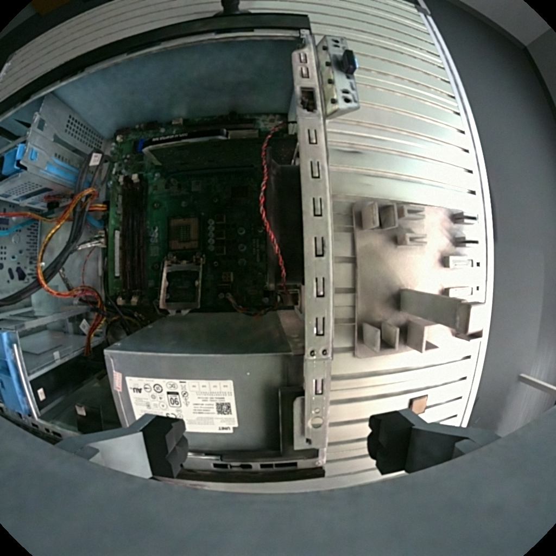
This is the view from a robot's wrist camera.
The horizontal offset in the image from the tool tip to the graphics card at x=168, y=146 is ten centimetres to the left.
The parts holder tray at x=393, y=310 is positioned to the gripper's right.
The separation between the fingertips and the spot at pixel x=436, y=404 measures forty-three centimetres.
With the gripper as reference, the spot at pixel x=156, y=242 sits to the left.
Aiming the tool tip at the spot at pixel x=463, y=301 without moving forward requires eighteen centimetres to the right and five centimetres up.
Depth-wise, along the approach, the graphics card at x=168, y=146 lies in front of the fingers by eleven centimetres.
